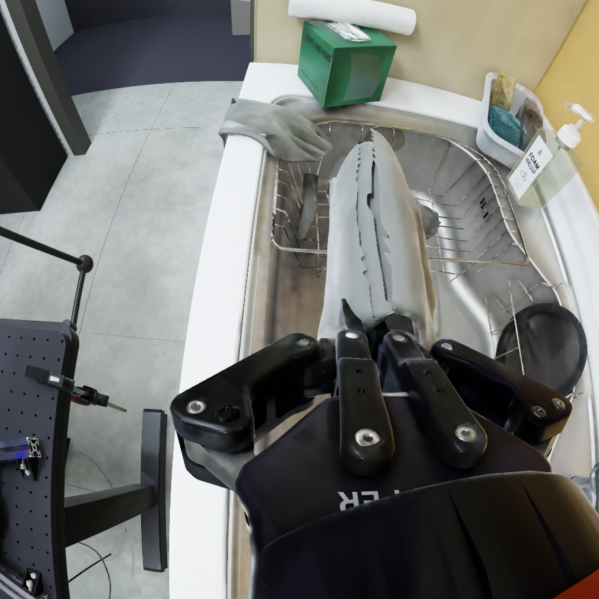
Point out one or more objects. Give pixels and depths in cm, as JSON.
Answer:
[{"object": "green tissue box", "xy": [336, 74], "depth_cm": 46.9}, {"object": "grey cloth", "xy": [370, 277], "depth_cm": 14.6}, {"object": "white plastic tray", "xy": [510, 159], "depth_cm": 51.4}, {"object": "wire dish rack", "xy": [434, 258], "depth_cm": 43.9}, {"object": "white paper towel roll", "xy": [399, 17], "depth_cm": 43.6}, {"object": "clear soap bottle", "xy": [545, 171], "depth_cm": 41.4}]

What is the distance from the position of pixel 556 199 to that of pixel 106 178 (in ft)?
5.987

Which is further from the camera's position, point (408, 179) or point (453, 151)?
point (408, 179)

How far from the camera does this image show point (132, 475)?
3.271 ft

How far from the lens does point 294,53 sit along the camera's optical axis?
0.570 m

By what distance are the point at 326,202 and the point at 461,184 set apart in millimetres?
275

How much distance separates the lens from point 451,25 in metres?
0.469

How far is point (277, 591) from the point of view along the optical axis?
0.039 metres

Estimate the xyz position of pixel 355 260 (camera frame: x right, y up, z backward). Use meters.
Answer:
(0.026, 0.018, -0.158)

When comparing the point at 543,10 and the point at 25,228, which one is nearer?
the point at 543,10

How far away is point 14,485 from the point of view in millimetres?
345

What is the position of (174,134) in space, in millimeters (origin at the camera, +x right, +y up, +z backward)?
(-677, 898, -1658)

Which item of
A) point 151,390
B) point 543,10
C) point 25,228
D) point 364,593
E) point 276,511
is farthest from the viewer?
point 25,228

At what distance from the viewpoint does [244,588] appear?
0.263 meters

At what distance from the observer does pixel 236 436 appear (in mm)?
81

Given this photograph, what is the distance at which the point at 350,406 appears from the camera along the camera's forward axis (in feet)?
0.273

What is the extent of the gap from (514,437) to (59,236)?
1.780 meters

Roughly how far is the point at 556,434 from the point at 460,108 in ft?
2.326
